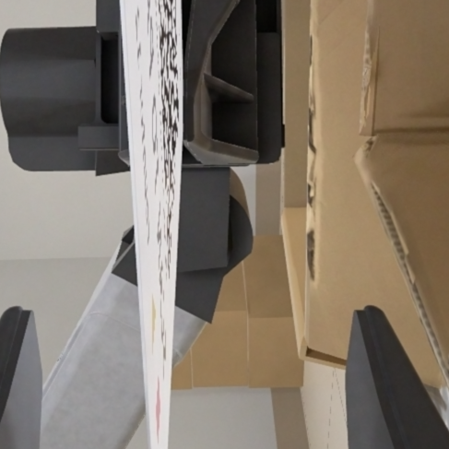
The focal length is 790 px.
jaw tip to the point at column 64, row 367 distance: 0.348 metres
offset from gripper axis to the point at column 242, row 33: right: 0.017 metres, then down: 0.050 metres
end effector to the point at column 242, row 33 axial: 0.212 metres
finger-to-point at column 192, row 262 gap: 0.300 metres
